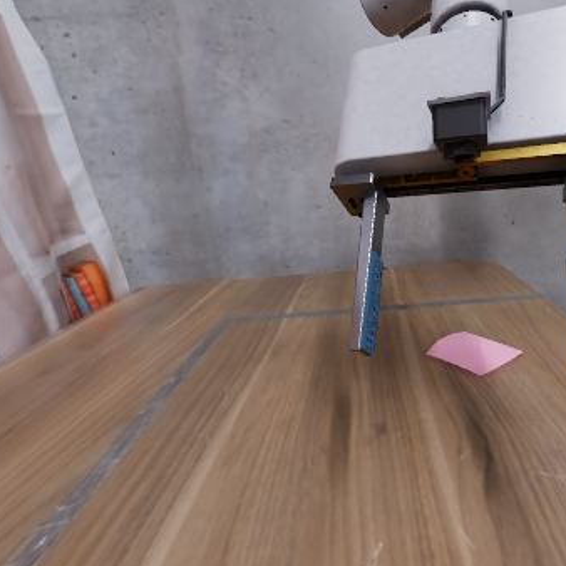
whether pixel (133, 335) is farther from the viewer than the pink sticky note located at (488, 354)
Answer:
yep
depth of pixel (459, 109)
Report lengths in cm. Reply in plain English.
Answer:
The camera depth at pixel (459, 109) is 14.4 cm.
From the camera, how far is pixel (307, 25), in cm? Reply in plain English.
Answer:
Pixel (307, 25) appears at a camera distance of 65.8 cm.
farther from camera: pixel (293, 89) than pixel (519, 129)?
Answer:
yep
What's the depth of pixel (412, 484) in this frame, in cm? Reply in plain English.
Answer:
Pixel (412, 484) appears at a camera distance of 25.1 cm.
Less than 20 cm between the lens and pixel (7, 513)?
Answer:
nope
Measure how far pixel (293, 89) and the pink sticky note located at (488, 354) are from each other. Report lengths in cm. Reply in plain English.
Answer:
Measured point to point, pixel (293, 89) and the pink sticky note located at (488, 354) are 59.1 cm apart.
